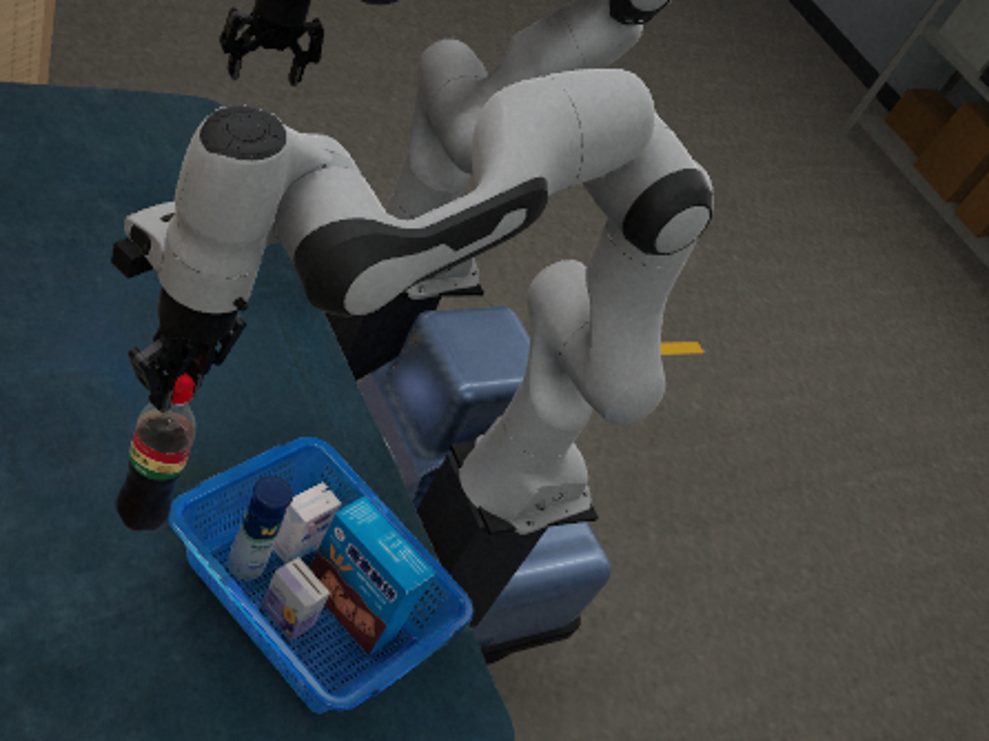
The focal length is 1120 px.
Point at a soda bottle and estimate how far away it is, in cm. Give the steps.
Position in the image: (143, 491)
Endpoints: (128, 457), (181, 471)
Size in the image = √((181 − 128)² + (471 − 457)²) = 55 px
Real size ≈ 5.8 cm
Distance = focal length × real size / size in the image = 1120 × 5.8 / 55 = 118.1 cm
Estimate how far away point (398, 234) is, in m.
0.972
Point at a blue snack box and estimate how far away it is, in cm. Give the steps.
Position in the image: (362, 549)
Endpoints: (326, 530), (405, 618)
Size in the image = √((405 − 326)² + (618 − 530)²) = 118 px
Real size ≈ 15.4 cm
Distance = focal length × real size / size in the image = 1120 × 15.4 / 118 = 146.2 cm
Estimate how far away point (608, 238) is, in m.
1.354
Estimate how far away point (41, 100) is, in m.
1.932
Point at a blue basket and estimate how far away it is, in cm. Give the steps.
Position in the image: (218, 540)
Endpoints: (233, 466), (405, 672)
Size in the image = √((405 − 233)² + (672 − 466)²) = 268 px
Real size ≈ 35.5 cm
Distance = focal length × real size / size in the image = 1120 × 35.5 / 268 = 148.4 cm
